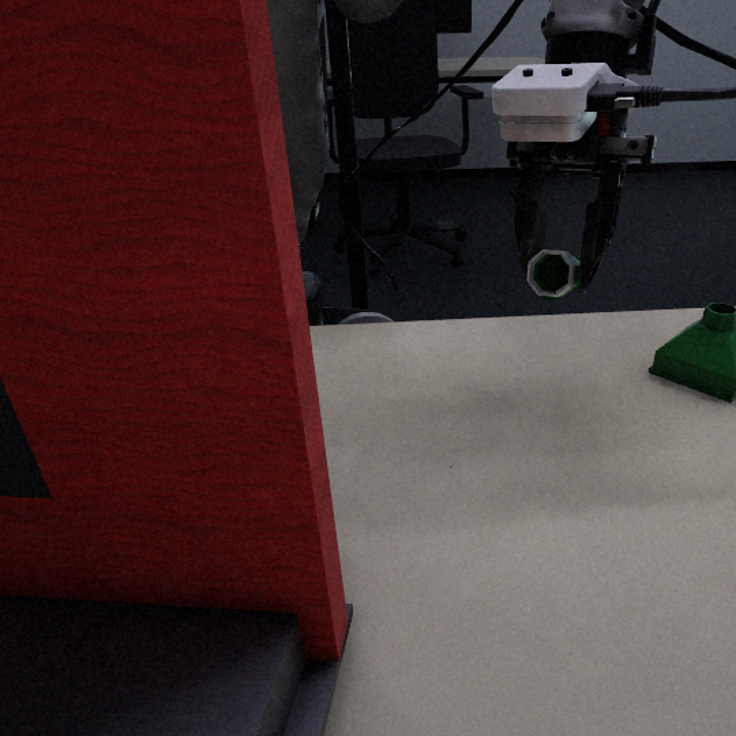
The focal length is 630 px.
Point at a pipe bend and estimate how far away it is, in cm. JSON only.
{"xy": [547, 263], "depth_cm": 40.7}
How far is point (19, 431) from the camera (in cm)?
21.8
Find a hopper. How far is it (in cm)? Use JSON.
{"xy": [714, 349], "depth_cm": 45.4}
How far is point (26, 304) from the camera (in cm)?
19.2
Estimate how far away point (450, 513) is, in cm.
35.6
